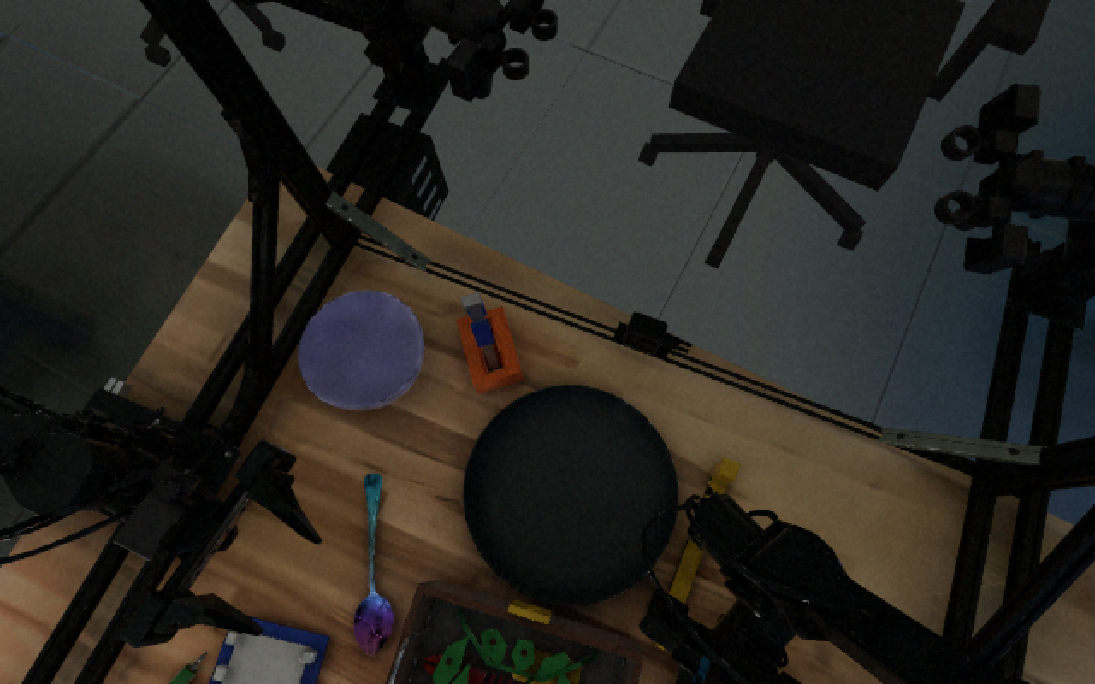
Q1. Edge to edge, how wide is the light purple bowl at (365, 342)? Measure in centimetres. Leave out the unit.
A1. 14.9

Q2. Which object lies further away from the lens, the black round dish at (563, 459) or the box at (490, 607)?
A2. black round dish

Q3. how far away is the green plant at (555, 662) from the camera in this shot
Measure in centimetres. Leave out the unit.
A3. 59.8

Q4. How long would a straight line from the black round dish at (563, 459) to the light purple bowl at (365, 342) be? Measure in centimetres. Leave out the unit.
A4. 30.2

